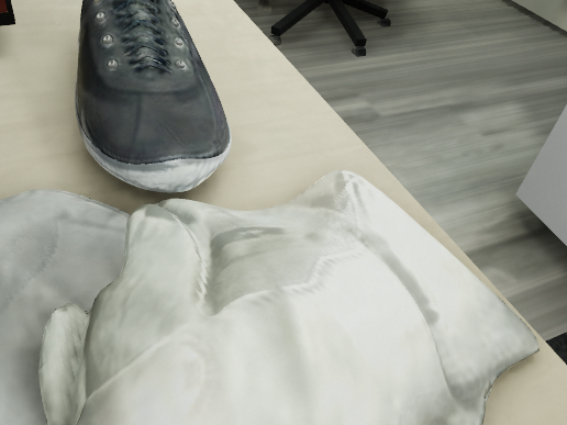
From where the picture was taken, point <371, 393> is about 0.182 m away.
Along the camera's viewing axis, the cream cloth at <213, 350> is 0.146 m out.
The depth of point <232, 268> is 0.187 m.
